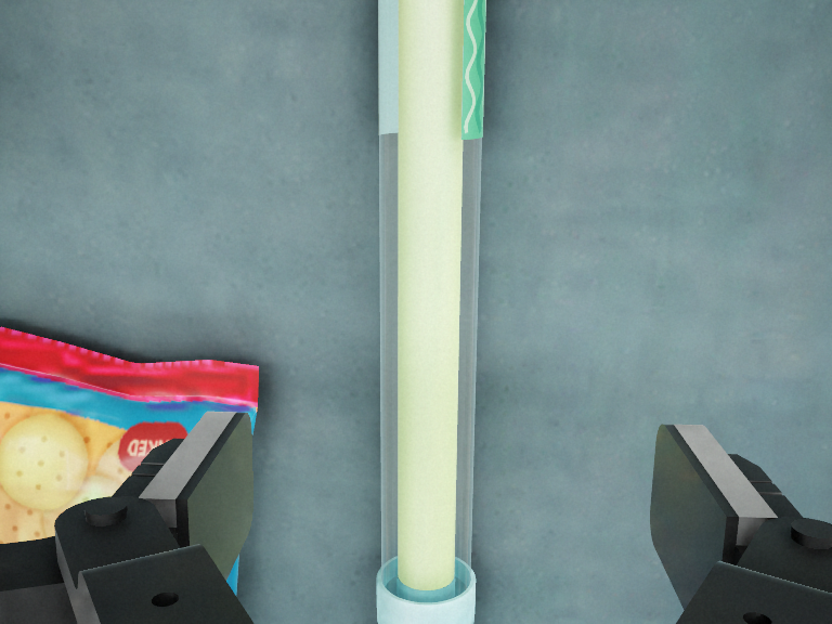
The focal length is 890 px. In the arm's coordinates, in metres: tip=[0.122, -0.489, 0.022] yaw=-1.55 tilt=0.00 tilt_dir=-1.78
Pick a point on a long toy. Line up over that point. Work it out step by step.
Long toy: pixel (428, 142)
Where the gripper would land: (449, 331)
Offset right in the picture ~ -0.007 m
Offset up in the picture ~ 0.051 m
Picture right, in the arm's axes = (cos(yaw), sin(yaw)) = (cos(-1.55), sin(-1.55)) = (0.021, -1.000)
Picture up, in the arm's axes = (-sin(yaw), cos(yaw)) = (1.000, 0.021)
Move = offset right * picture right + offset up * picture up = -0.007 * (0.021, -1.000) + 0.051 * (1.000, 0.021) = (0.051, 0.008) m
New position = tip + move = (0.122, -0.489) + (0.051, 0.008) = (0.173, -0.481) m
Distance to move = sqrt(0.051**2 + 0.008**2) = 0.052 m
Lined up already (within 0.02 m)? 0.052 >= 0.02, so no
